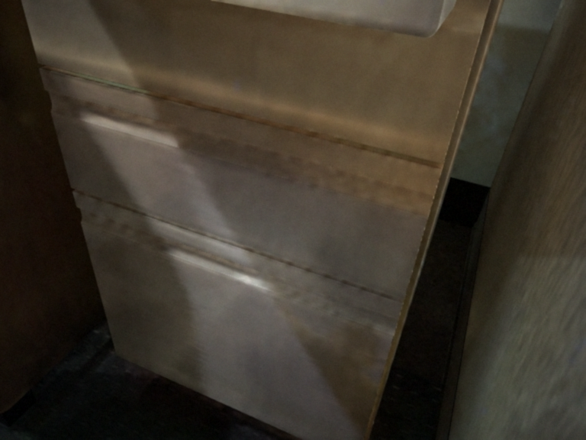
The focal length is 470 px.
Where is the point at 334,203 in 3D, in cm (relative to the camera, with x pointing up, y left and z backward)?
(1.4, -3.5, -39.4)

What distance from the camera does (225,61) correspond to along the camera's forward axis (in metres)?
0.363

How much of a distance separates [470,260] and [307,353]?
2.079ft

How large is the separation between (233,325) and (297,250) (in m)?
0.160

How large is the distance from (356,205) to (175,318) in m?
0.317

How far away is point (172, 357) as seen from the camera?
2.125 feet

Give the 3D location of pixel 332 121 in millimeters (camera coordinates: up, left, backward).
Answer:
(74, -30, -354)

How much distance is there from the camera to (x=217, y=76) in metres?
0.373

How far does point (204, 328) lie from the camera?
1.888 ft

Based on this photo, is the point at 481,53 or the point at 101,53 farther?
the point at 101,53

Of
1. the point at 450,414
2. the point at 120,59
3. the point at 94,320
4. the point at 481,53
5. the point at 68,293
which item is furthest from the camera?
the point at 94,320

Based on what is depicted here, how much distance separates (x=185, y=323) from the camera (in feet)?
1.929

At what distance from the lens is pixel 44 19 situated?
0.414m

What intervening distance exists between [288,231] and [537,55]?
780 mm

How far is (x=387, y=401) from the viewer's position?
2.511 feet

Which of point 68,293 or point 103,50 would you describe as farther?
point 68,293

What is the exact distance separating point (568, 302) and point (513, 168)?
1.791 ft

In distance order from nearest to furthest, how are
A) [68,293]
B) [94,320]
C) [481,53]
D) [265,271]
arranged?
[481,53] → [265,271] → [68,293] → [94,320]

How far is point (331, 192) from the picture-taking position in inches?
15.33

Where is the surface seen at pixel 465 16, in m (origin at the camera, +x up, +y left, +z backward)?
(0.123, -0.104, -0.284)

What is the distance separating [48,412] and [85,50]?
573mm

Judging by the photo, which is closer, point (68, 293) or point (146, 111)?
point (146, 111)

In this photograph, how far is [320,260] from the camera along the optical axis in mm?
436
